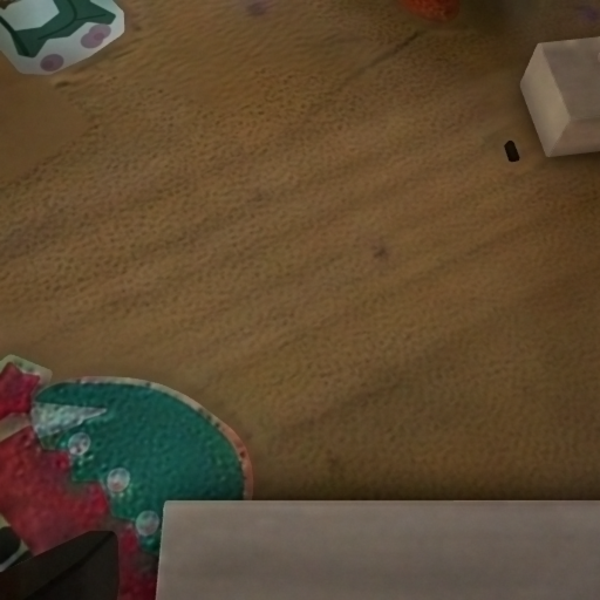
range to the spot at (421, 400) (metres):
0.12
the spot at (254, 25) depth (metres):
0.17
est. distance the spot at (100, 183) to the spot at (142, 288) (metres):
0.03
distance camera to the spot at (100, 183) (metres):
0.15
